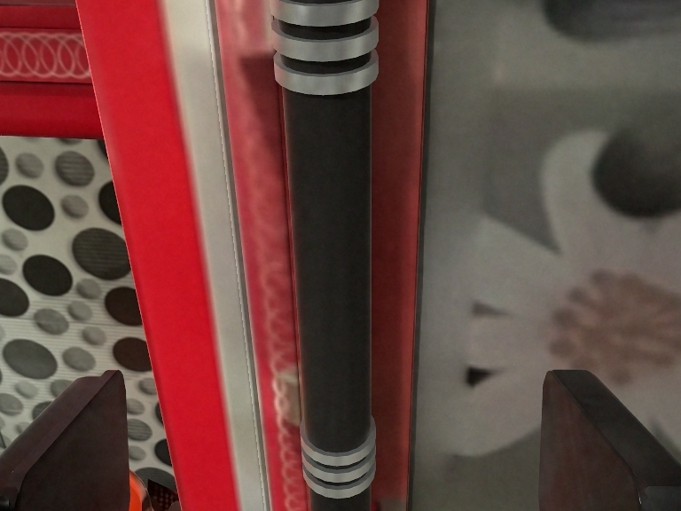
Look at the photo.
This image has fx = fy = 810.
Out of the spot at pixel <675, 95> and the spot at pixel <308, 82>, which is closer in? Answer: The spot at pixel <308, 82> is the nearer one.
Out of the spot at pixel <430, 114> and the spot at pixel <486, 354>, which is closer in? Answer: The spot at pixel <430, 114> is the nearer one.
Depth to the spot at pixel <677, 175>, please. Round it. Answer: Roughly 16 cm.
Tell me the distance from the viewpoint to the spot at pixel <542, 97>. Round it. Answer: Around 15 cm.
How far away from the viewer does the spot at pixel <522, 222> sit? Round it. Answer: 17 cm.
